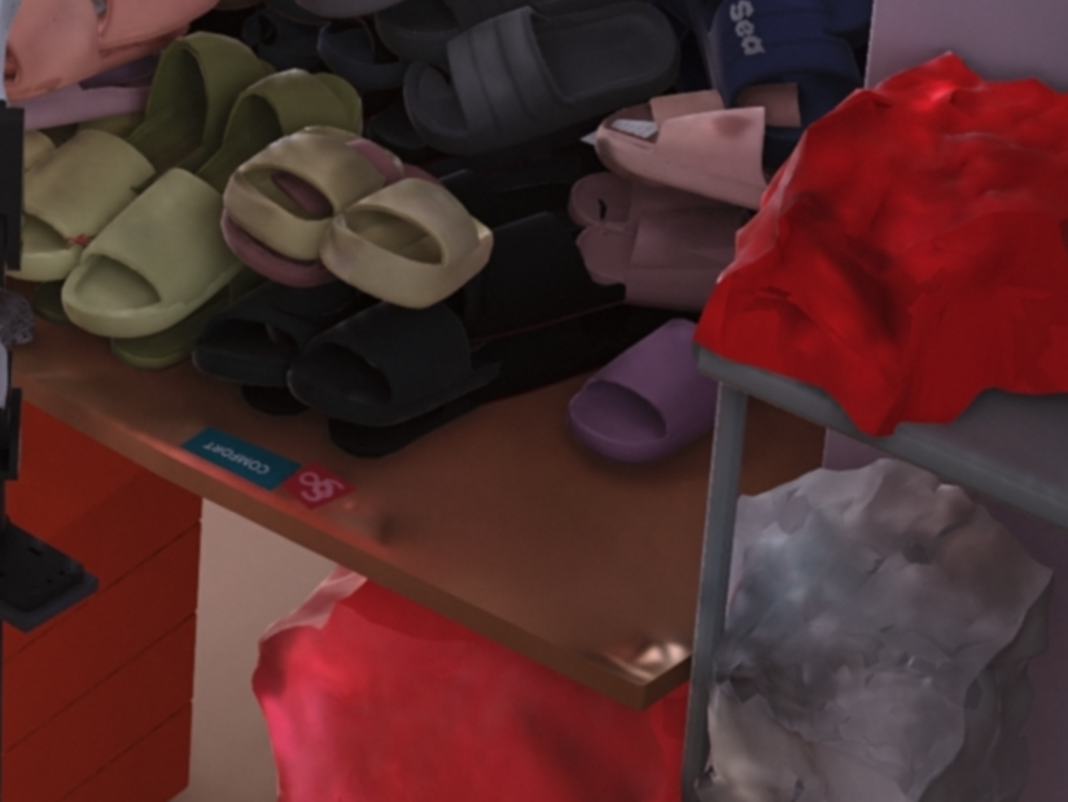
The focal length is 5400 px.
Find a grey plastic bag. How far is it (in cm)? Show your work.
Position in the image: (917, 728)
Endpoints: (709, 667), (1029, 720)
Apparent span = sqrt((1029 - 709)^2 + (720 - 667)^2) = 324 px
True span: about 24.0 cm
Depth = focal length * true span / apparent span = 5400 * 24.0 / 324 = 400.0 cm
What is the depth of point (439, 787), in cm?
425.4
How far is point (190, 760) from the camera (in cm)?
523.8
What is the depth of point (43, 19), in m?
4.424
